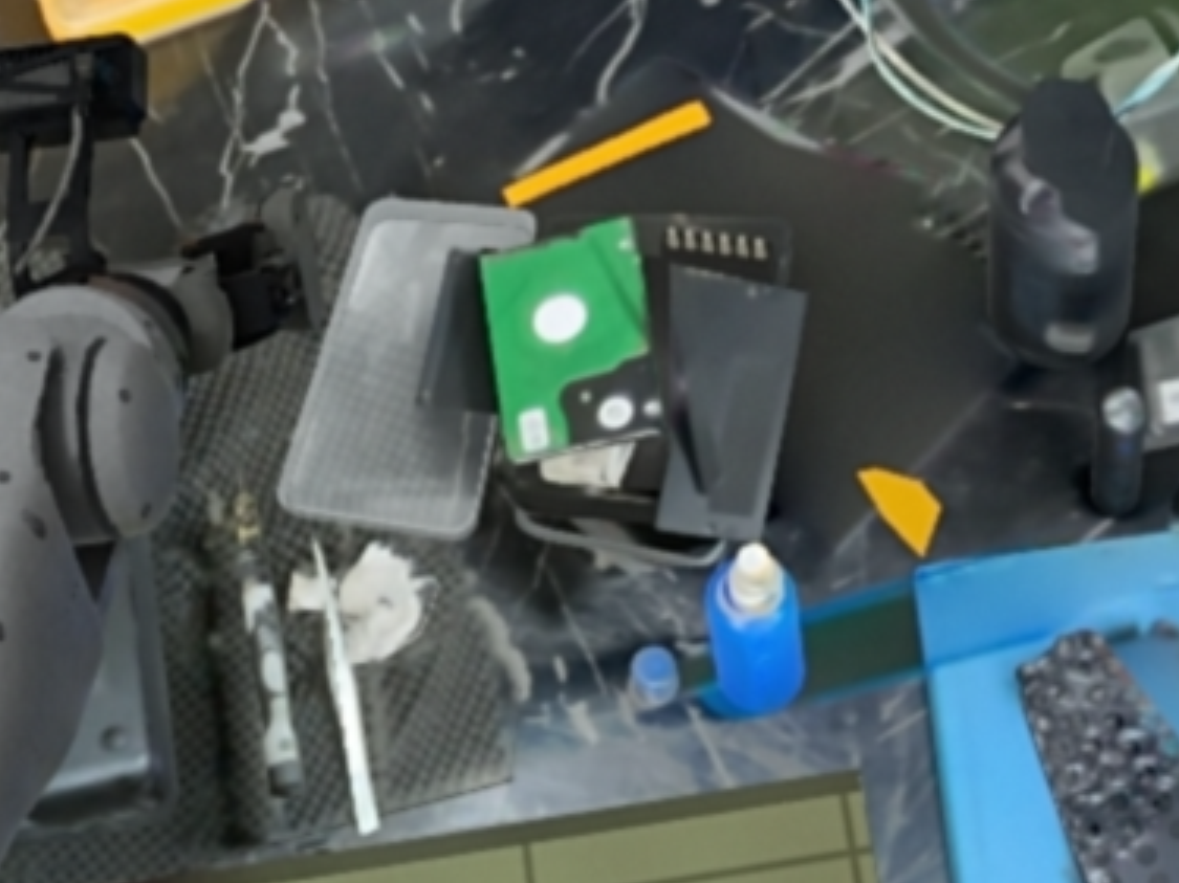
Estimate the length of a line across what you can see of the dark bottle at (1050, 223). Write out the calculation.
Real size ~ 6.3 cm
Endpoints: (988, 223), (1138, 223)
Size in the image = 1138 - 988 = 150 px
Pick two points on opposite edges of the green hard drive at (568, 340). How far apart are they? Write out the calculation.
Real size ~ 6.9 cm
Endpoints: (493, 352), (650, 329)
Size in the image = sqrt((650 - 493)**2 + (352 - 329)**2) = 159 px
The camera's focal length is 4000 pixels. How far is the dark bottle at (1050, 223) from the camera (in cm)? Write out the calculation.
Depth = focal length * real size / size in the image = 4000 * 6.3 / 150 = 168.0 cm
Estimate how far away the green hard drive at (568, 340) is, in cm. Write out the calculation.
Depth = focal length * real size / size in the image = 4000 * 6.9 / 159 = 173.6 cm
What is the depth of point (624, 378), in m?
1.724
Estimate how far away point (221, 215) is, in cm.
183.5
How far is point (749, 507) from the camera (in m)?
1.701
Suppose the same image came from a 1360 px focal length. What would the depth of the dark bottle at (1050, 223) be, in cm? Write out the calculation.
Depth = focal length * real size / size in the image = 1360 * 6.3 / 150 = 57.1 cm
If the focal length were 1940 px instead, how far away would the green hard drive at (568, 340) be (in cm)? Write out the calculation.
Depth = focal length * real size / size in the image = 1940 * 6.9 / 159 = 84.2 cm
